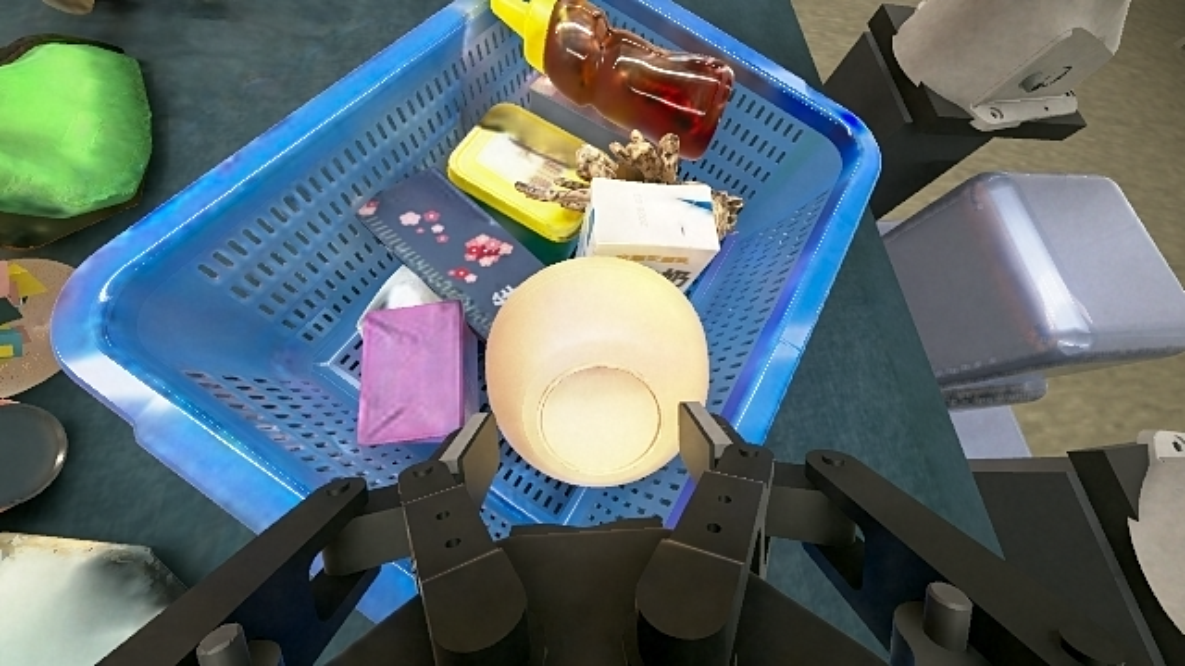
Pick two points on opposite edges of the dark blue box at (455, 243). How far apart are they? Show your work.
True span ≈ 5.5 cm
Edges: (421, 279), (486, 212)
Span in the image = √((486 - 421)² + (279 - 212)²) = 93 px
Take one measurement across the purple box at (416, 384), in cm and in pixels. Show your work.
True span ≈ 6.9 cm
Edges: (414, 305), (419, 441)
Span in the image = √((419 - 414)² + (441 - 305)²) = 136 px
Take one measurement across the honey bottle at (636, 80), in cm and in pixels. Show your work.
True span ≈ 10.8 cm
Edges: (546, 40), (721, 118)
Span in the image = √((721 - 546)² + (118 - 40)²) = 192 px
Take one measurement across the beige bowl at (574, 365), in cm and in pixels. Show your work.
True span ≈ 10.3 cm
Edges: (597, 257), (597, 486)
Span in the image = 486 - 257 = 229 px
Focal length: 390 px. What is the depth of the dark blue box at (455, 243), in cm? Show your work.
Depth = focal length · true span / span in the image = 390 · 5.5 / 93 = 23.1 cm
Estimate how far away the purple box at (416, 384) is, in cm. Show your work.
Depth = focal length · true span / span in the image = 390 · 6.9 / 136 = 19.8 cm
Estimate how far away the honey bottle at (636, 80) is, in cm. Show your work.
Depth = focal length · true span / span in the image = 390 · 10.8 / 192 = 21.9 cm
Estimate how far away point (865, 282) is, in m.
0.342
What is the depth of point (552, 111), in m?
0.283
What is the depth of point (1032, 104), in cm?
42.9
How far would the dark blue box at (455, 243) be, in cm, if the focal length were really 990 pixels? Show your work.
Depth = focal length · true span / span in the image = 990 · 5.5 / 93 = 58.5 cm
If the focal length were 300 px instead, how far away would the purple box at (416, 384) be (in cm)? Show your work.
Depth = focal length · true span / span in the image = 300 · 6.9 / 136 = 15.2 cm
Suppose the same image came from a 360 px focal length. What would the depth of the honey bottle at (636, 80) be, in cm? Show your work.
Depth = focal length · true span / span in the image = 360 · 10.8 / 192 = 20.3 cm
